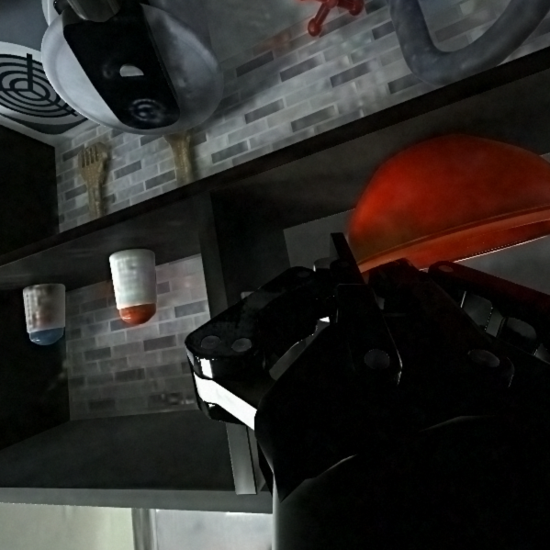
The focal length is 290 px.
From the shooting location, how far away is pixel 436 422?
64 mm

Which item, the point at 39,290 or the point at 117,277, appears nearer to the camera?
the point at 117,277

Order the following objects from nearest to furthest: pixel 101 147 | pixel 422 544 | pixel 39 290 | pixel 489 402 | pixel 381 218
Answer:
pixel 422 544 < pixel 489 402 < pixel 381 218 < pixel 39 290 < pixel 101 147

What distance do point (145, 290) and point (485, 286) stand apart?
0.745ft

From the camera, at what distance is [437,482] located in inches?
1.35

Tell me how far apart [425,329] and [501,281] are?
0.144 feet

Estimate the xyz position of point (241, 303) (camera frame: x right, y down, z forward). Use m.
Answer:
(-0.011, 0.009, 0.102)

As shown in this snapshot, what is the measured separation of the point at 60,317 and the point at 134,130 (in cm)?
20.5

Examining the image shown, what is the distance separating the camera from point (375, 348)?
0.074 meters

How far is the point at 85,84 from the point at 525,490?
11.38 inches

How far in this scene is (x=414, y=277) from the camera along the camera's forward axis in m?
0.112

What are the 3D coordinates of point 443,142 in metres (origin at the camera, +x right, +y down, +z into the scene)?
(0.074, -0.059, 0.124)

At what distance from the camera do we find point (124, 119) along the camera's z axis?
0.228 metres

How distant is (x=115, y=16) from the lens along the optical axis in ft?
0.521

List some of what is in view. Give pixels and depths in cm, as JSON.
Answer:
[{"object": "wooden slotted spatula", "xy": [93, 171], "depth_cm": 36.0}, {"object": "red bowl", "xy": [424, 189], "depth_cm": 11.2}, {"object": "white shaker", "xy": [129, 283], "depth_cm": 23.7}]

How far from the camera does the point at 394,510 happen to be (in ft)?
0.115

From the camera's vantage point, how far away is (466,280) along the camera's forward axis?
10.7 cm

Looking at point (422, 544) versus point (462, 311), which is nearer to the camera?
point (422, 544)
